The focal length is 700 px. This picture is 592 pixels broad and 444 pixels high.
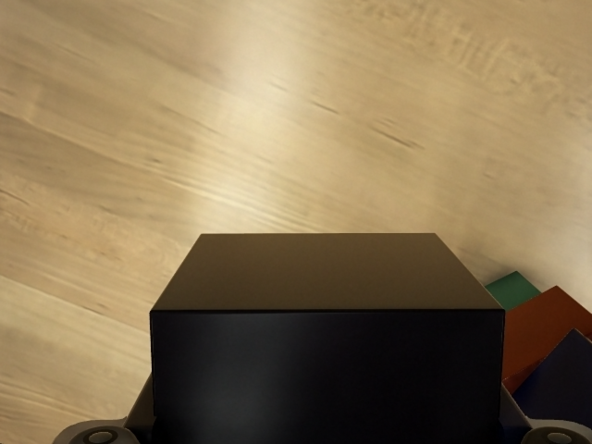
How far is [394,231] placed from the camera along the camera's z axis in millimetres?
356

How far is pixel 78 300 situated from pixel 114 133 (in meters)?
0.09

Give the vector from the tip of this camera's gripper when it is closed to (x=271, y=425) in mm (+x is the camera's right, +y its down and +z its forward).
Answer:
(-11, -2, -40)

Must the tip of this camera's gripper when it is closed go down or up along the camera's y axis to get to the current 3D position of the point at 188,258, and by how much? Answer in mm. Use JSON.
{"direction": "up", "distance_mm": 32}

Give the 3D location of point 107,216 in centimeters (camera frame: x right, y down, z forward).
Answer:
(-9.5, -0.3, 35.2)

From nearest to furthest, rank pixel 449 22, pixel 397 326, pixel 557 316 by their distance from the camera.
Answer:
pixel 397 326 < pixel 557 316 < pixel 449 22

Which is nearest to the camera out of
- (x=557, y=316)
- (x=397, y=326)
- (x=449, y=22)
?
(x=397, y=326)

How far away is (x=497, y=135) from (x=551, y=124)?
0.090 feet

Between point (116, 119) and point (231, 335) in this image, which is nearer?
point (231, 335)

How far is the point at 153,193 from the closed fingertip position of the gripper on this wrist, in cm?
20.0

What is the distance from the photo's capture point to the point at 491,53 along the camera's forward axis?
33.7 centimetres

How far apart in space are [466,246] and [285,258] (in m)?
0.21

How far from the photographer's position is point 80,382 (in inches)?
14.63

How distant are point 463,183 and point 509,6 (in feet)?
0.29

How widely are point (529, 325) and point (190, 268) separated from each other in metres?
0.19

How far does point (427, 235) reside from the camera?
0.628ft

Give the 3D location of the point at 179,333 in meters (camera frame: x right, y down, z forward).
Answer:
(-0.021, 0.021, 0.129)

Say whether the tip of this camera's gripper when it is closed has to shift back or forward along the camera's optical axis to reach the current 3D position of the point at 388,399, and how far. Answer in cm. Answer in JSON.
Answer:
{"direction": "back", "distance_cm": 4.1}

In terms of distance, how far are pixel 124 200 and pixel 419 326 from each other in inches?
9.75

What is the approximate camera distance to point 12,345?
0.37m

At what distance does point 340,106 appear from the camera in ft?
1.12

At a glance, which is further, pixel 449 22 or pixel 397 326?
pixel 449 22

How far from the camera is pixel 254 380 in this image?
131 mm

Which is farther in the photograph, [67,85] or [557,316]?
[67,85]

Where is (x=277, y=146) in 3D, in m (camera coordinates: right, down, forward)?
(-0.009, -0.037, 0.345)

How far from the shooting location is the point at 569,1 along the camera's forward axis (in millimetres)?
332

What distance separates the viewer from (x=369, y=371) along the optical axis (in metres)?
0.13
